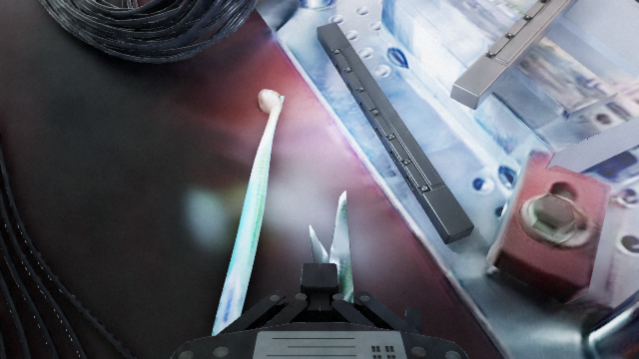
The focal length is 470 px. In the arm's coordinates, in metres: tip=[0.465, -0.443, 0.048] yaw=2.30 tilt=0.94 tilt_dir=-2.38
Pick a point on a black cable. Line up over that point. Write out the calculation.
Black cable: pixel (61, 284)
Going straight down, the gripper lands at: (323, 314)
Offset right in the image ≈ -0.151 m
Offset up in the image ≈ 0.021 m
Image right, in the arm's axes = (cos(yaw), sin(yaw)) = (cos(2.30), sin(2.30)) = (-0.666, 0.746)
Image up, in the arm's axes = (-sin(yaw), cos(yaw)) = (-0.746, -0.666)
Move = offset right * image right + offset up * image up = -0.151 * (-0.666, 0.746) + 0.021 * (-0.746, -0.666) = (0.085, -0.127) m
Goal = tip + move = (0.465, -0.443) + (0.085, -0.127) = (0.550, -0.570) m
Distance to move = sqrt(0.085^2 + (-0.127)^2) = 0.153 m
Already lined up (within 0.02 m)? 0.153 >= 0.02, so no
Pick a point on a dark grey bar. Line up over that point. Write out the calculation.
Dark grey bar: pixel (416, 161)
Going straight down, the gripper lands at: (323, 314)
Offset right in the image ≈ 0.061 m
Offset up in the image ≈ 0.101 m
Image right, in the arm's axes = (cos(yaw), sin(yaw)) = (cos(2.30), sin(2.30)) = (-0.666, 0.746)
Image up, in the arm's axes = (-sin(yaw), cos(yaw)) = (-0.746, -0.666)
Move = offset right * image right + offset up * image up = 0.061 * (-0.666, 0.746) + 0.101 * (-0.746, -0.666) = (-0.116, -0.022) m
Goal = tip + move = (0.465, -0.443) + (-0.116, -0.022) = (0.349, -0.465) m
Distance to move = sqrt((-0.116)^2 + (-0.022)^2) = 0.118 m
Already lined up (within 0.02 m)? 0.118 >= 0.02, so no
